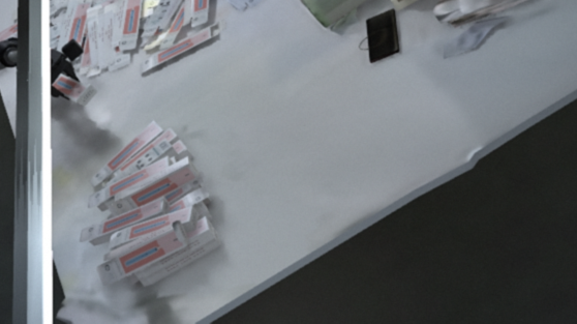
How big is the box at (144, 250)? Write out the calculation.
Actual size ~ 21.5 cm
Edges: (98, 274), (184, 231)
Size in pixels = sqrt((184 - 98)**2 + (274 - 231)**2) = 96 px
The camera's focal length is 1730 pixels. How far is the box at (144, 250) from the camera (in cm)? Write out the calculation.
Distance from the camera = focal length * actual size / size in pixels = 1730 * 21.5 / 96 = 387.4 cm
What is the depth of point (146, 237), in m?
3.670
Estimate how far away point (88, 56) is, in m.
4.530
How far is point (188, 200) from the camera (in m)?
3.761
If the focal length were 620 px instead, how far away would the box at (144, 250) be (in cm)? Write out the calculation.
Distance from the camera = focal length * actual size / size in pixels = 620 * 21.5 / 96 = 138.9 cm
